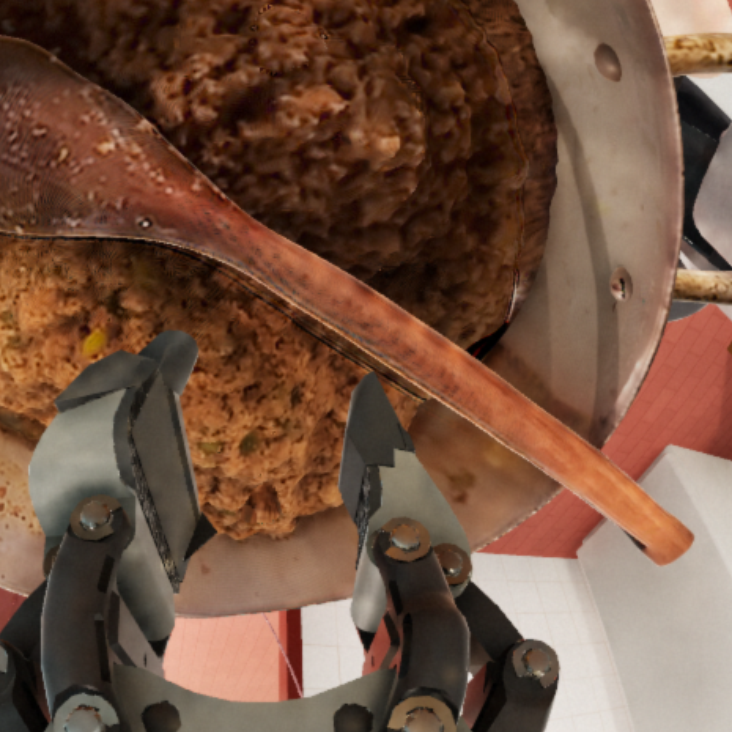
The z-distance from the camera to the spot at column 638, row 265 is 0.153 m.
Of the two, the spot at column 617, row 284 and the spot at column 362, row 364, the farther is the spot at column 362, row 364.
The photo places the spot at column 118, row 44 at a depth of 0.133 m.
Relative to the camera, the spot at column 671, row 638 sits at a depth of 1.376 m.
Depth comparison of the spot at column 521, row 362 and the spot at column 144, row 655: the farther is the spot at column 521, row 362.
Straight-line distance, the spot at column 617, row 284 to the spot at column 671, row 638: 1.811 m.
